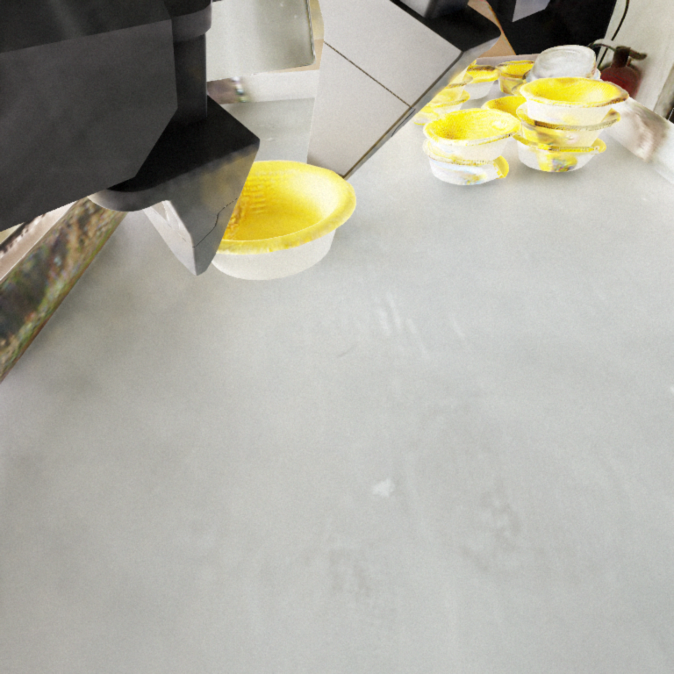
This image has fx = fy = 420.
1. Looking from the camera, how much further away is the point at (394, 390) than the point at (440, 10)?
5.0 centimeters more distance.
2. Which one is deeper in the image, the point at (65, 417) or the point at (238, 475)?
I'd go with the point at (65, 417).
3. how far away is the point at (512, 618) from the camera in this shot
Depth: 11.2 centimeters.
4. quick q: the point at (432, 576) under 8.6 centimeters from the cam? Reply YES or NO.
NO
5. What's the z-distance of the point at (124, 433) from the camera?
It's about 16.2 centimeters away.
